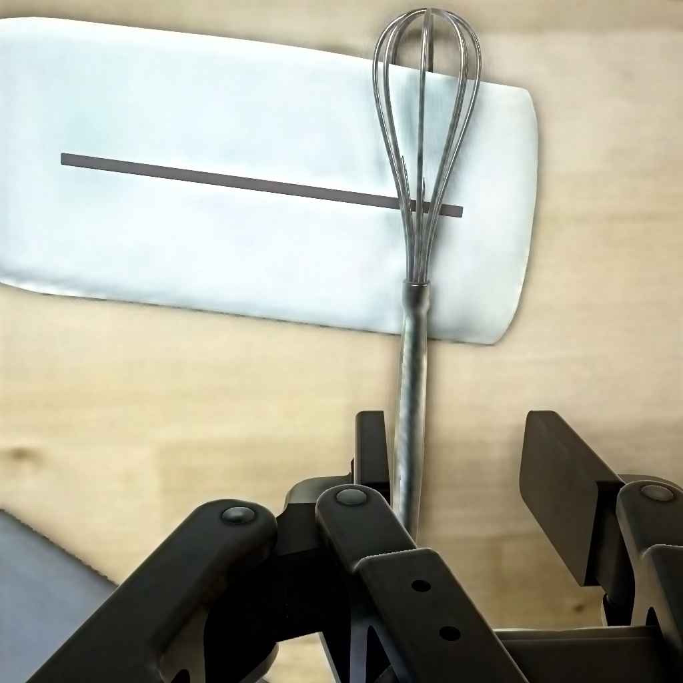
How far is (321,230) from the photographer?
0.179m

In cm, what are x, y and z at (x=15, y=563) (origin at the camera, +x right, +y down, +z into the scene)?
(-8.3, 5.7, 18.8)

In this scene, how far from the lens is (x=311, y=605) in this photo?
12.0cm

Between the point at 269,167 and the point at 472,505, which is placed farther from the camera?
the point at 472,505

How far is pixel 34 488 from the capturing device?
19.9cm

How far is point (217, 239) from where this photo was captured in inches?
7.04

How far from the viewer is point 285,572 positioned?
11.6 cm

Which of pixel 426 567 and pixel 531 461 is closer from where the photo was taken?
pixel 426 567

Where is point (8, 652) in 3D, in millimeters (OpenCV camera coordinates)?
(-75, 70, 165)

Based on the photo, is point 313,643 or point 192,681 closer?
point 192,681

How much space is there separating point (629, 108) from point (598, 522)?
103 millimetres

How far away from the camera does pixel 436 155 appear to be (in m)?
0.176

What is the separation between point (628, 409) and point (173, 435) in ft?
0.405

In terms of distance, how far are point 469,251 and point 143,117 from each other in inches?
3.30

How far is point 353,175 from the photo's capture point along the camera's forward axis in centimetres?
17.6

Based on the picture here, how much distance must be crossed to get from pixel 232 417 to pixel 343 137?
0.078m

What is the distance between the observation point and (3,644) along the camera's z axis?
166 millimetres
